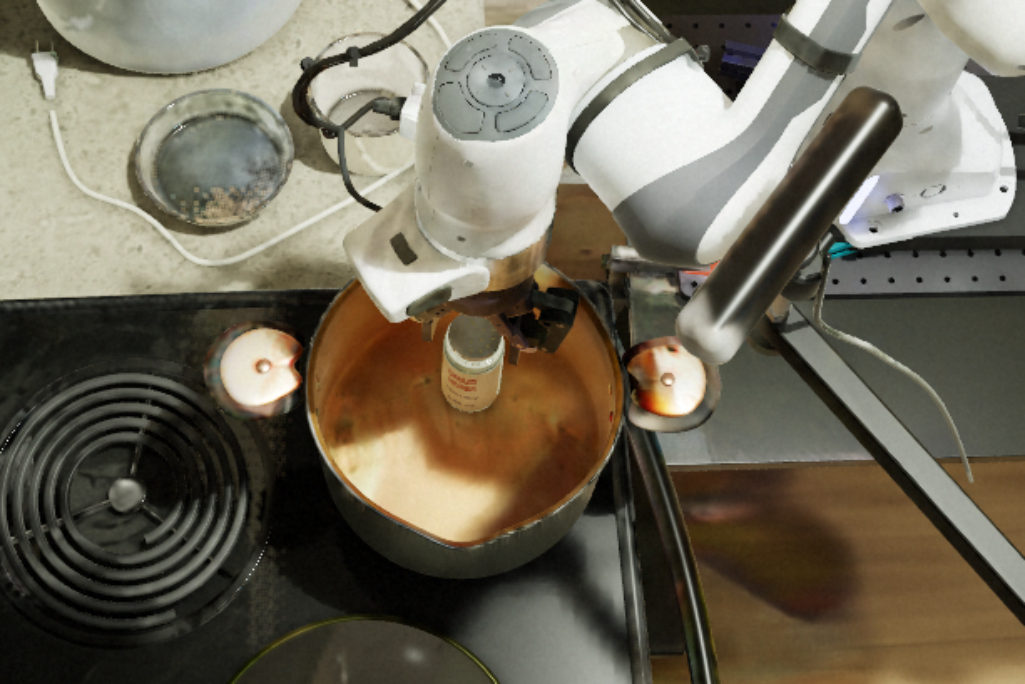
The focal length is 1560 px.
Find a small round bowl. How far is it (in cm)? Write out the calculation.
Position in the image: (176, 168)
Edge pixels: (135, 157), (293, 157)
Span in the image = 293 - 135 = 158 px
Real span ≈ 13.5 cm
Depth = focal length · real span / span in the image = 1560 · 13.5 / 158 = 133.3 cm
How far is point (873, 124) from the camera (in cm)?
79.4
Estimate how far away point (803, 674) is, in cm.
214.6
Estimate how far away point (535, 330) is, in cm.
112.5
